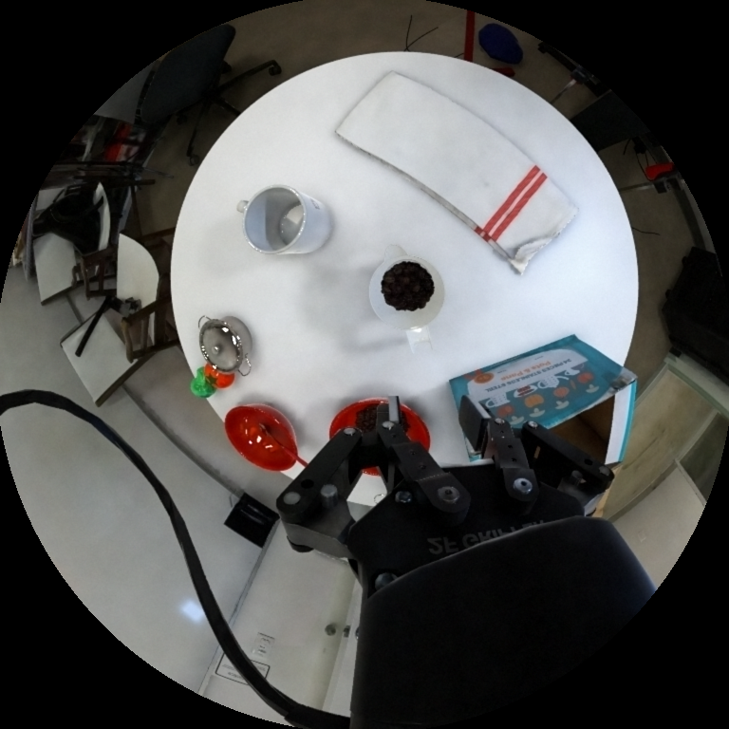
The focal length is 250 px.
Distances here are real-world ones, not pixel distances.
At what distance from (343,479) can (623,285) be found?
1.662 feet

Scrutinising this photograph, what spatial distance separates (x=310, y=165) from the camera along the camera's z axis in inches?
10.99

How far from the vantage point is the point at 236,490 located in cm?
99.1

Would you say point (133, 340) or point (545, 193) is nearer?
point (545, 193)

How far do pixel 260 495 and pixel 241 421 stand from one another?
83.9 cm

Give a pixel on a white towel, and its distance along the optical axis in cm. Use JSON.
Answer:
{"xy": [476, 176], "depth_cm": 24.5}

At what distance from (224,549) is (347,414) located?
94.7 centimetres

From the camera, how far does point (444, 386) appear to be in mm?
391

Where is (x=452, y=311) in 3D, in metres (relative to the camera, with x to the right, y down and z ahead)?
(0.124, -0.074, 0.340)

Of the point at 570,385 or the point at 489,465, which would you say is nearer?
the point at 489,465

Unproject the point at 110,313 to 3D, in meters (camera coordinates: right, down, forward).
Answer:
(-1.609, -0.322, 1.014)

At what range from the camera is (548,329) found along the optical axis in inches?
12.62

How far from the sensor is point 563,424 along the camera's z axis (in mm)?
339

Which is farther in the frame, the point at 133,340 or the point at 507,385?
the point at 133,340

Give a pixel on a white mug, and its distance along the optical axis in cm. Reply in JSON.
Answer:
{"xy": [276, 232], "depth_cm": 31.2}

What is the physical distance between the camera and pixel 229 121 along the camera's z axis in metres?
0.76

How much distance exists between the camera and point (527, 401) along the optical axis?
25.7 centimetres

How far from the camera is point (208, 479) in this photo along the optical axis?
3.067 feet

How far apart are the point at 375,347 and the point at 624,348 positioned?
1.555ft
